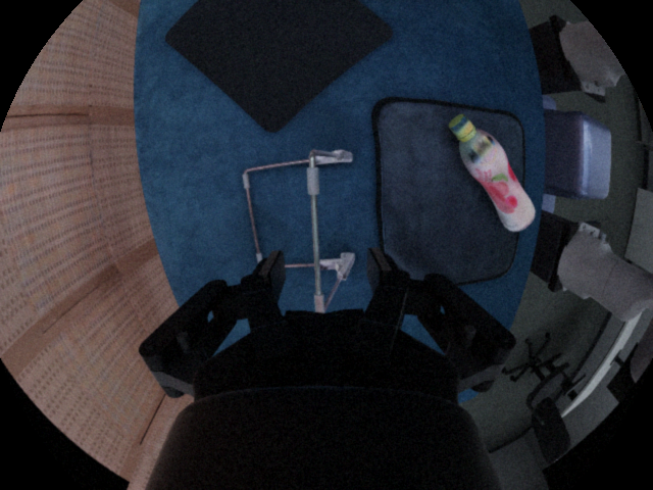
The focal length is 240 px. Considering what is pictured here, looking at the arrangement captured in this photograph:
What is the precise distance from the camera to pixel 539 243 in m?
0.434

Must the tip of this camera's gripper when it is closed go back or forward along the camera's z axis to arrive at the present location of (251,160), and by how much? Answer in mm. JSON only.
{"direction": "forward", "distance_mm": 148}

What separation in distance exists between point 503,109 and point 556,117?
0.894ft

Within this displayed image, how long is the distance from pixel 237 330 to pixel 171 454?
1.424ft

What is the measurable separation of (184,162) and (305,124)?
19.0 cm

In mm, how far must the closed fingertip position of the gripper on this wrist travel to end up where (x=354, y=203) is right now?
193

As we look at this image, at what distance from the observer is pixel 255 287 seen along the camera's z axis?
106mm

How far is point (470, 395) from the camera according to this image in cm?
54.6

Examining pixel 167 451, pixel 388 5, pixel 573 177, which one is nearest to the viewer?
pixel 167 451

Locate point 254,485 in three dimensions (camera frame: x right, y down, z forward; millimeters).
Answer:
(-8, 26, 15)

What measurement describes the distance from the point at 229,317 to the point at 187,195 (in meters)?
0.287

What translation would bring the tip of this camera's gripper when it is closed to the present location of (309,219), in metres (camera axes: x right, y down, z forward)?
(-0.024, -0.048, 0.181)

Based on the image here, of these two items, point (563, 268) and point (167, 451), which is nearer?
point (167, 451)

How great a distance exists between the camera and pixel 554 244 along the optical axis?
0.380 metres

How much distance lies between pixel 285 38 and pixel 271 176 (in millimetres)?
206

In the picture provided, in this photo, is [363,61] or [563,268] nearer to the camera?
[363,61]

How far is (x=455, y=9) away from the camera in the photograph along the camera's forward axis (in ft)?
0.691

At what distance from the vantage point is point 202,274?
1.196ft

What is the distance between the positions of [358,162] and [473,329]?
28.0cm

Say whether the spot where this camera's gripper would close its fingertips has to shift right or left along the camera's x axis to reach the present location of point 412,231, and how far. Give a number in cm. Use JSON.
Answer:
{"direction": "right", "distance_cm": 13.0}

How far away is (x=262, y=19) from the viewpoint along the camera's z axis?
0.733ft

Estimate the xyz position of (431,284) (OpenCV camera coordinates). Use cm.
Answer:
(4.9, 1.8, 10.2)

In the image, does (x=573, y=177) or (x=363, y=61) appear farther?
(x=573, y=177)

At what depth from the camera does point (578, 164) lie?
0.968ft

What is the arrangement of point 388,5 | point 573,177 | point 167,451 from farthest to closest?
point 573,177 → point 388,5 → point 167,451

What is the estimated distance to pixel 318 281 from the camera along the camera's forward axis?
0.636 ft

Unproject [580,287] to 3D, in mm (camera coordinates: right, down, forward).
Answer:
(575, 96, 312)
